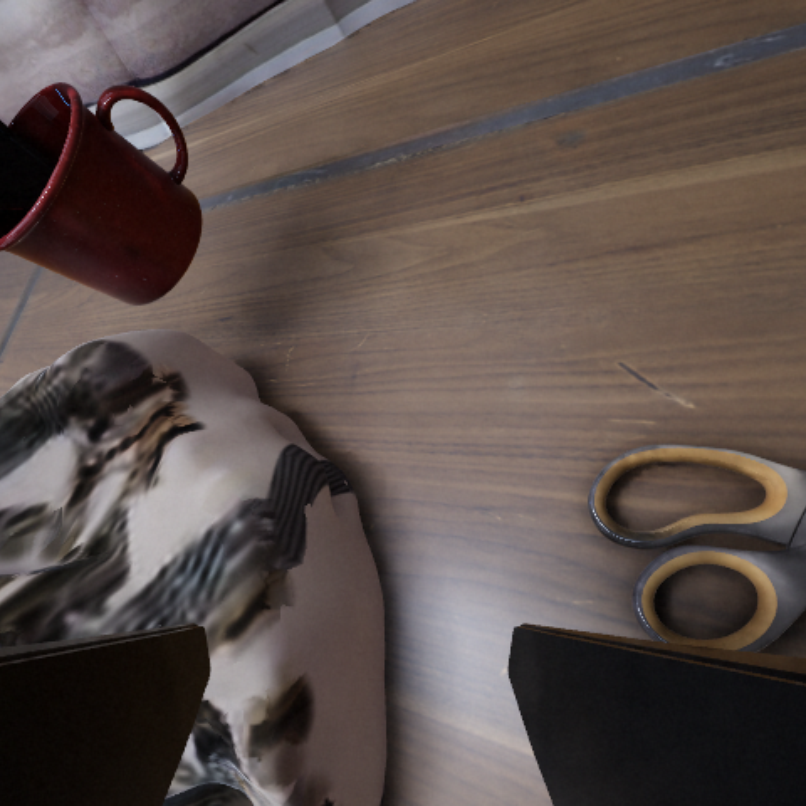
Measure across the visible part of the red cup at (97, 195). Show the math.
Real size ≈ 10.0 cm
Opposite edges: (67, 276), (138, 87)
Apparent size = √((138 − 67)² + (276 − 87)²) = 202 px
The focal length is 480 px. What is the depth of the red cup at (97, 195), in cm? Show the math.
Depth = focal length × real size ÷ apparent size = 480 × 10.0 ÷ 202 = 23.8 cm
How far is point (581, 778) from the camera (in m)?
0.061
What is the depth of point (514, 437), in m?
0.246
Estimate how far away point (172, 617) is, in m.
0.181
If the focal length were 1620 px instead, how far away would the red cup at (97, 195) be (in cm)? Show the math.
Depth = focal length × real size ÷ apparent size = 1620 × 10.0 ÷ 202 = 80.2 cm
